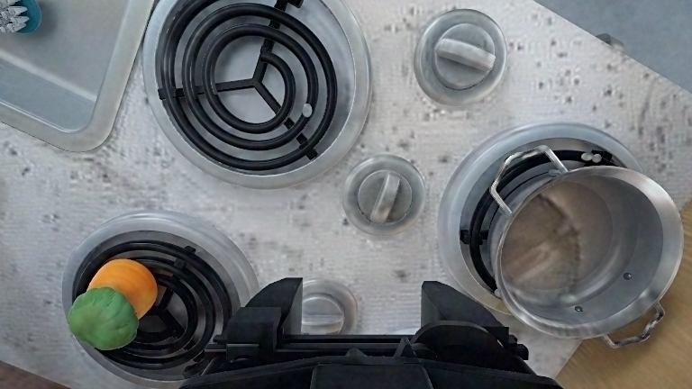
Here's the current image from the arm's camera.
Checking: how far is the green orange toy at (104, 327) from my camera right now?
18.0 cm.

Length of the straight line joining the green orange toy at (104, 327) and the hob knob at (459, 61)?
23.9 cm.

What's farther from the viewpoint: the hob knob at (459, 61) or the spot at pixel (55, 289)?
The spot at pixel (55, 289).

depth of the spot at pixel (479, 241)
21.7 cm.

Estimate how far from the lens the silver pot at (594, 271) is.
21.9 cm.

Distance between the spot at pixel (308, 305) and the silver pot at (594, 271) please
18.4 cm.

